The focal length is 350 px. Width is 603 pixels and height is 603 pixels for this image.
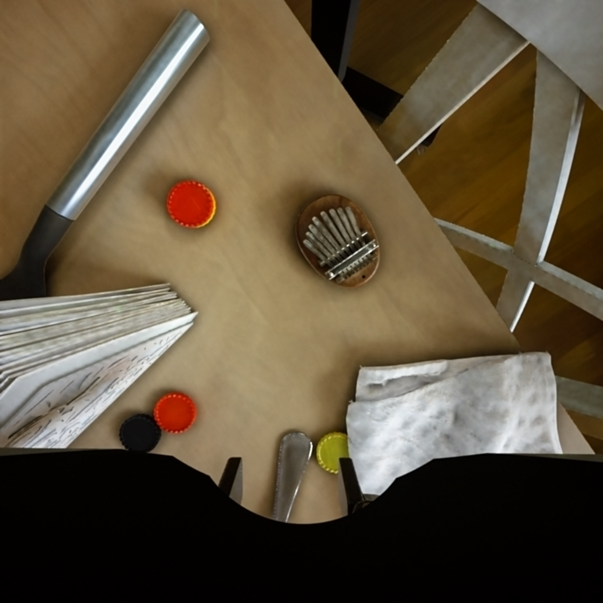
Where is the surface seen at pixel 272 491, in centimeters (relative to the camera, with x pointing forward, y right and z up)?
(28.6, -2.3, -15.5)

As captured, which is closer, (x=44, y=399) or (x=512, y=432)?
(x=44, y=399)

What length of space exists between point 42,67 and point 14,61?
20 mm

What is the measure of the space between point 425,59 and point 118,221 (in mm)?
1020

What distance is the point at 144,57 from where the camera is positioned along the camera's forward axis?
0.821 feet

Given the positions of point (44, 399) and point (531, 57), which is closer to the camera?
point (44, 399)

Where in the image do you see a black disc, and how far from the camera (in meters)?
(147, 435), 0.276 meters

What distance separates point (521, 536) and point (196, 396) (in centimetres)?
28.6

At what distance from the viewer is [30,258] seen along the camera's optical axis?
0.242 metres

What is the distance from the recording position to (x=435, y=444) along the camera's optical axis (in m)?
0.257

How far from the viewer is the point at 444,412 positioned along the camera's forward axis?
0.254 metres

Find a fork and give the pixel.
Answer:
(292, 447)

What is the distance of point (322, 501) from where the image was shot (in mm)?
287

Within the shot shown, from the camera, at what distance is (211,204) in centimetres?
24.6

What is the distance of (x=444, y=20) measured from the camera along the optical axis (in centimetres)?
93.4

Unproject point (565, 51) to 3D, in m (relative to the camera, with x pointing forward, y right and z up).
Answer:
(0.167, 0.126, 0.119)

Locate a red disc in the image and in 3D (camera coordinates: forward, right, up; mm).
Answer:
(182, 412), at (274, -93, -87)

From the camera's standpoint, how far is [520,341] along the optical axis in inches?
40.46

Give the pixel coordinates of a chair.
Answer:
[562,26]

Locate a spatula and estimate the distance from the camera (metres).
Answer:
[139,101], 0.229 metres

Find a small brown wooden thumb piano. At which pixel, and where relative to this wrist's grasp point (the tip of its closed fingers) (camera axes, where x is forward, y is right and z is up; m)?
[332,219], offset (0.064, 0.027, 0.145)

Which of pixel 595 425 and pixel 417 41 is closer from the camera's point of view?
pixel 595 425

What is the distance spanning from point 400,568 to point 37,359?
14.1 cm
